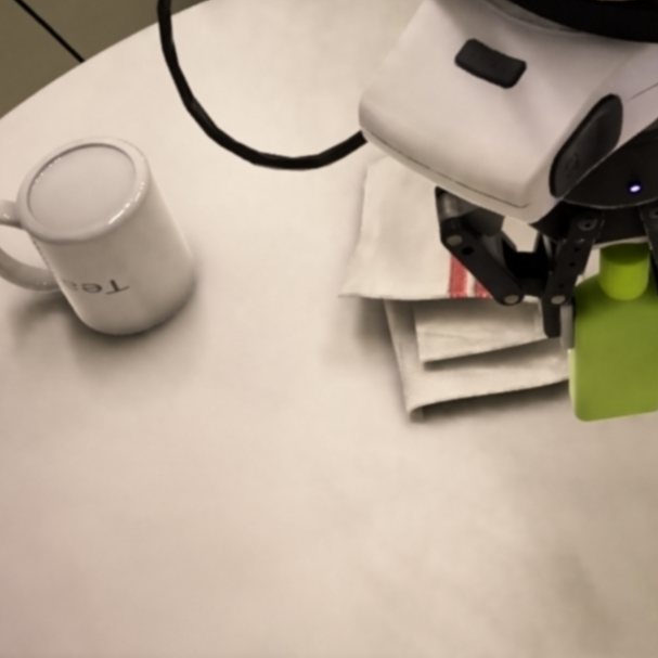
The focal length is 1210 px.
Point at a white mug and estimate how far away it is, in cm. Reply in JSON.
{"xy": [82, 214], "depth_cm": 69.4}
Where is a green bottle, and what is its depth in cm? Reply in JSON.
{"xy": [630, 337], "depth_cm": 50.8}
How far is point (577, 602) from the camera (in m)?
0.604
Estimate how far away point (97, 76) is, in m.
0.911
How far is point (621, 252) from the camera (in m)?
0.473
